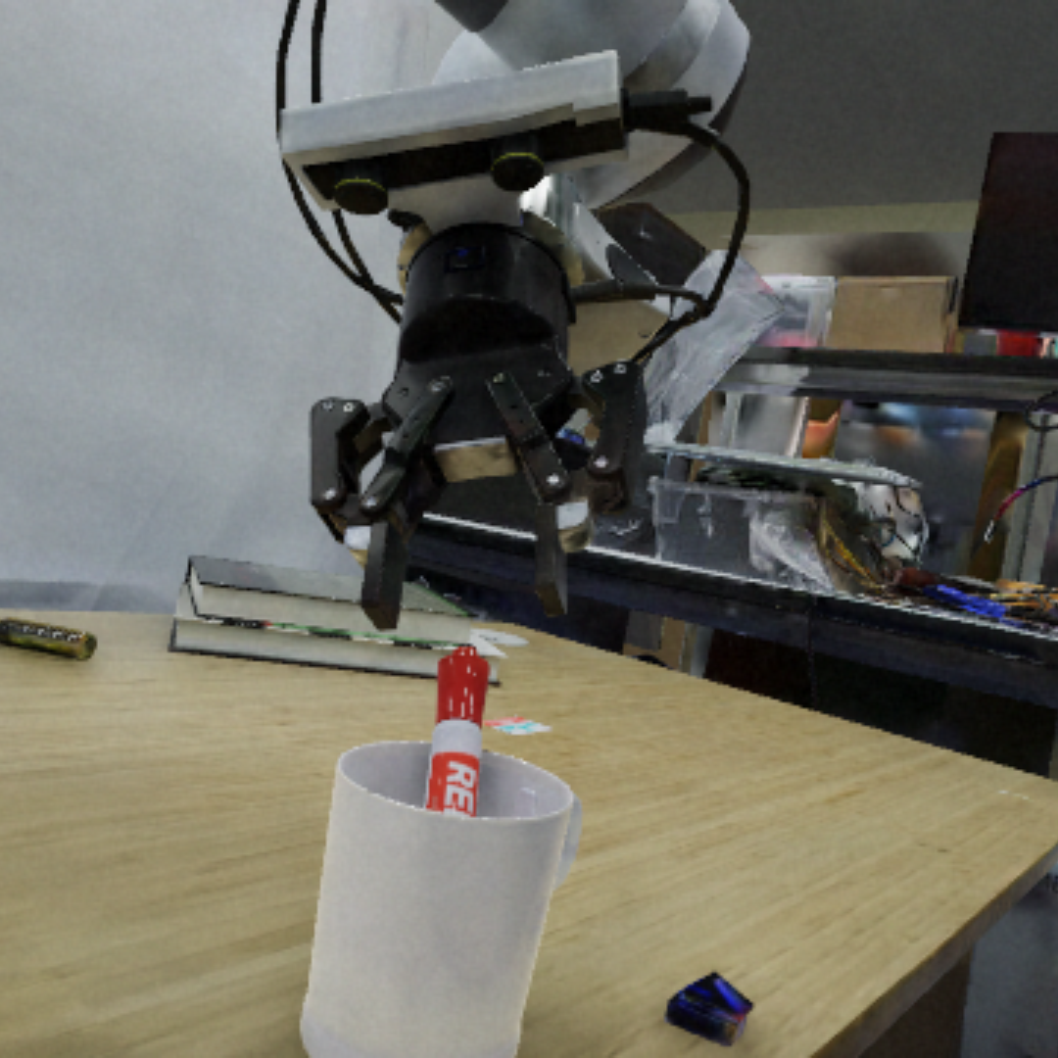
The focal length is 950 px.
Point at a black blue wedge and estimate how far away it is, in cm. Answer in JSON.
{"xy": [721, 1000], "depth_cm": 33.4}
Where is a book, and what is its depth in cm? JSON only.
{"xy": [271, 648], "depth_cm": 80.4}
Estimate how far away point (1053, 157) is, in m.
1.855
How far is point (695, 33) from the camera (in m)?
0.420
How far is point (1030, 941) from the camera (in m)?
1.024
